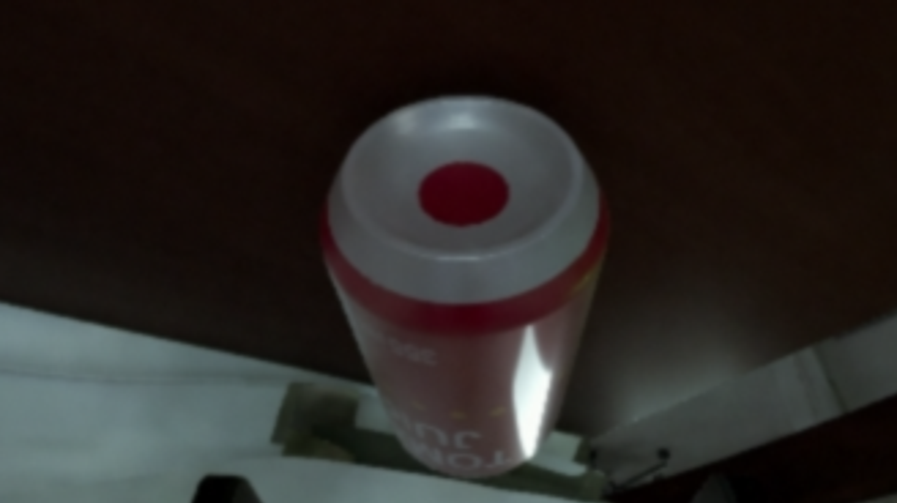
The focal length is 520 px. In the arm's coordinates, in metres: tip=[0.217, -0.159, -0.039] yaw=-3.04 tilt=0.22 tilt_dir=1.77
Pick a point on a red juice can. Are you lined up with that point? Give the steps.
Red juice can: at (501, 217)
Where the gripper would land: (480, 382)
Gap right in the picture ≈ 0.005 m
Gap up in the picture ≈ 0.028 m
Picture right, in the arm's axes = (cos(yaw), sin(yaw)) = (cos(-3.04), sin(-3.04)) = (-0.995, -0.101)
Picture up, in the arm's axes = (-sin(yaw), cos(yaw)) = (0.101, -0.995)
Move = gap right * picture right + gap up * picture up = 0.005 * (-0.995, -0.101) + 0.028 * (0.101, -0.995) = (-0.002, -0.028) m
New position = tip + move = (0.217, -0.159) + (-0.002, -0.028) = (0.215, -0.187) m
Distance to move = sqrt((-0.002)^2 + (-0.028)^2) = 0.028 m
Lined up (within 0.02 m)? 0.028 >= 0.02, so no
